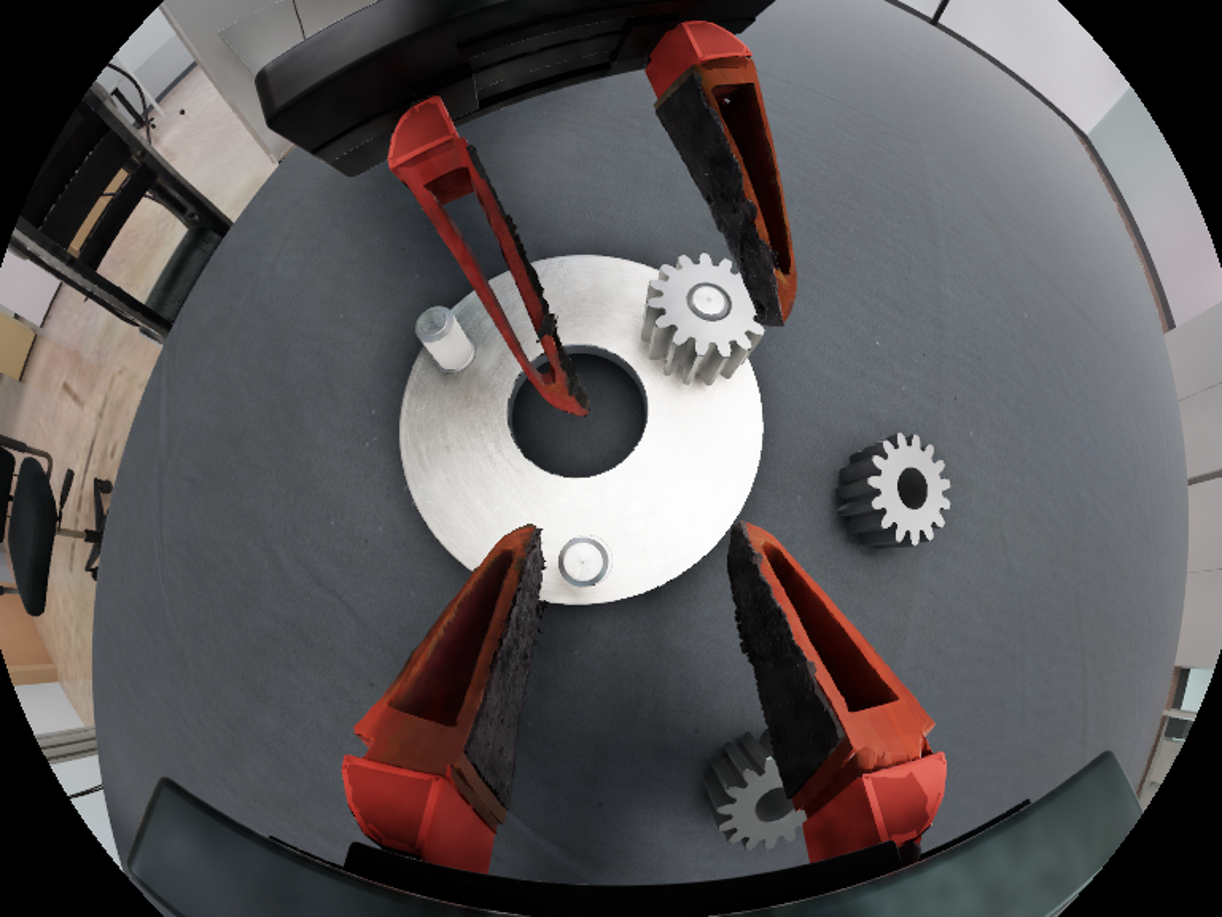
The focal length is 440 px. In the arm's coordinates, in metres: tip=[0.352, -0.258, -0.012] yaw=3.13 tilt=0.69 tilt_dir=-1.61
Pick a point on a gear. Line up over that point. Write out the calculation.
Gear: pixel (883, 484)
Going straight down, the gripper lands at: (626, 558)
Offset right in the image ~ 0.090 m
Offset up in the image ~ 0.023 m
Image right, in the arm's axes = (cos(yaw), sin(yaw)) = (cos(3.13), sin(3.13)) = (-1.000, 0.012)
Image up, in the arm's axes = (-sin(yaw), cos(yaw)) = (-0.012, -1.000)
Move = offset right * image right + offset up * image up = 0.090 * (-1.000, 0.012) + 0.023 * (-0.012, -1.000) = (-0.090, -0.022) m
Goal = tip + move = (0.352, -0.258) + (-0.090, -0.022) = (0.262, -0.280) m
Length of the move = sqrt((-0.090)**2 + (-0.022)**2) = 0.093 m
Lined up to begin with (within 0.02 m)? 0.093 >= 0.02, so no
